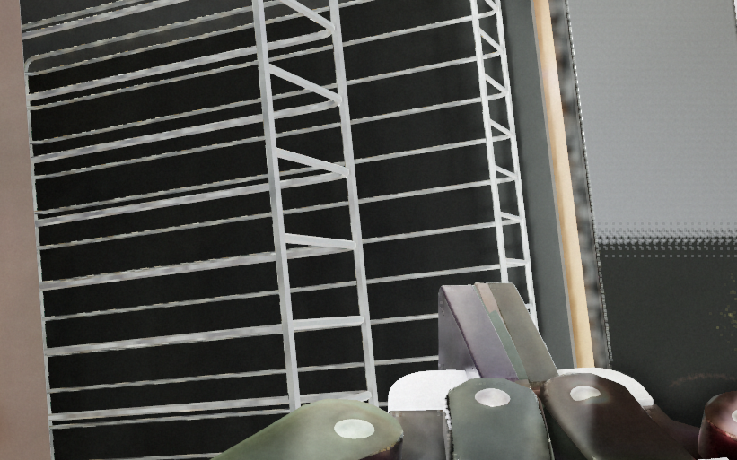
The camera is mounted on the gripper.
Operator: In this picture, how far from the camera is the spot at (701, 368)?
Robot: ~5.6 in
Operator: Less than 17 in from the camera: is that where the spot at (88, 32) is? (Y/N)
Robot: N
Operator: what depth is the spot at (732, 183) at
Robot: ~5.7 in
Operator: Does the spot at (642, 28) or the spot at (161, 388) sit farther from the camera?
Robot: the spot at (161, 388)
